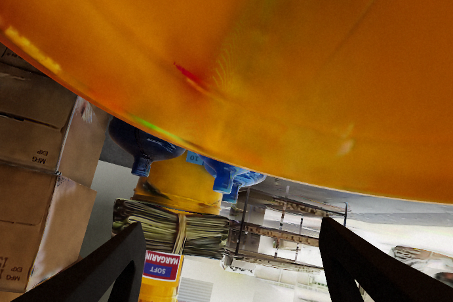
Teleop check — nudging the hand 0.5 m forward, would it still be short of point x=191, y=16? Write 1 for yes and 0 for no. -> 0
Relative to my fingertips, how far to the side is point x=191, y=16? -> left 0.034 m
